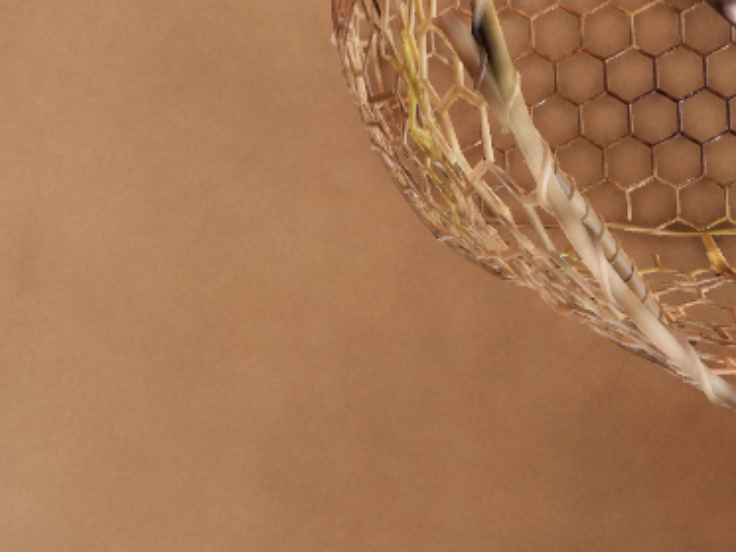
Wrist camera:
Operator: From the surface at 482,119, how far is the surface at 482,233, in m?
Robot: 0.093 m
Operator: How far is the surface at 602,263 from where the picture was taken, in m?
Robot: 0.351 m
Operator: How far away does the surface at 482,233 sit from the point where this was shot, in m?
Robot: 0.464 m
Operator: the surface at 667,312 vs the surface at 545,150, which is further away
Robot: The surface at 667,312
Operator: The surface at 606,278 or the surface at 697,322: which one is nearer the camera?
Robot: The surface at 606,278
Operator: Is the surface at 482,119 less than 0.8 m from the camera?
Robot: Yes
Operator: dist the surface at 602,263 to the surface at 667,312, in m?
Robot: 0.298 m
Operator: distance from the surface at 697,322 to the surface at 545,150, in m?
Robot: 0.320 m
